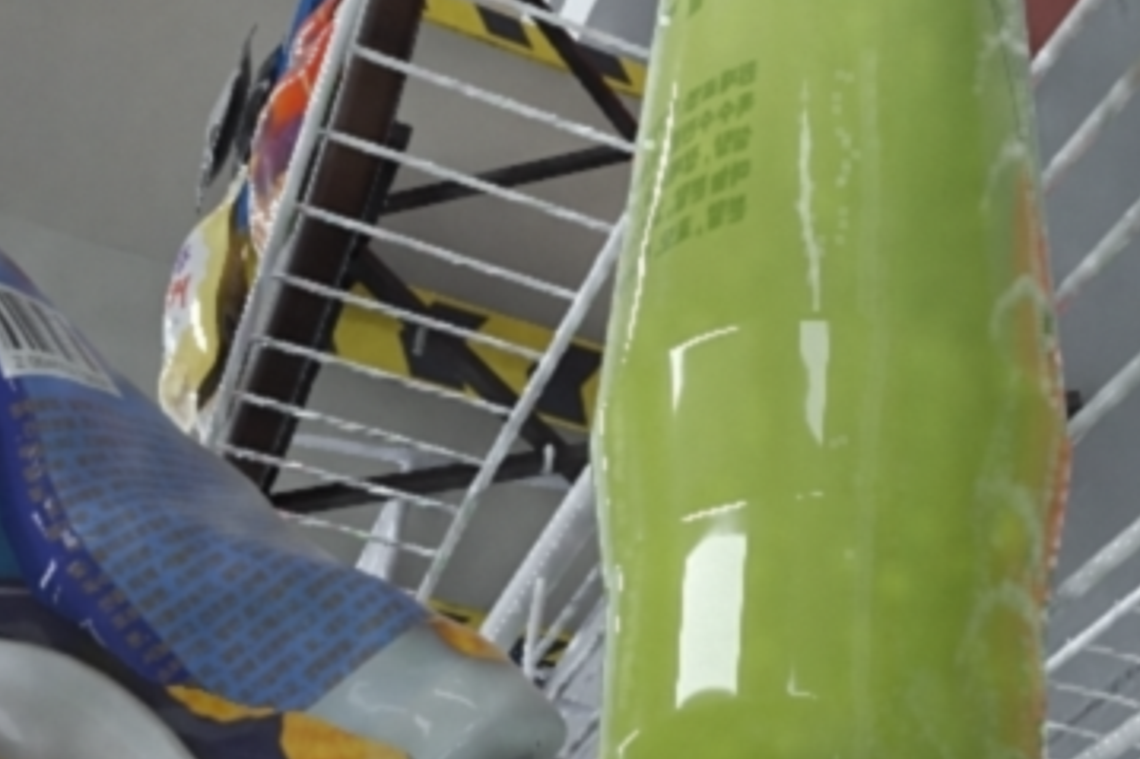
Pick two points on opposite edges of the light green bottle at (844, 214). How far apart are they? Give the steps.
Actual size ≈ 3.7 cm
Endpoints: (625, 203), (1047, 225)
Apparent size = √((1047 − 625)² + (225 − 203)²) = 423 px
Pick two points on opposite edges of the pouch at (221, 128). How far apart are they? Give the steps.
Actual size ≈ 24.9 cm
Endpoints: (197, 210), (253, 28)
Apparent size = √((253 − 197)² + (210 − 28)²) = 190 px
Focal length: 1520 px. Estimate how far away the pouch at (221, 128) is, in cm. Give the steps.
Depth = focal length × actual size ÷ apparent size = 1520 × 24.9 ÷ 190 = 199.2 cm
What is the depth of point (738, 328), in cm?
11.3
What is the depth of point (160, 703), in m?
0.293
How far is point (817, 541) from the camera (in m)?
0.103
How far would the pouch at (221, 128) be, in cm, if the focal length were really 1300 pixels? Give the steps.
Depth = focal length × actual size ÷ apparent size = 1300 × 24.9 ÷ 190 = 170.4 cm
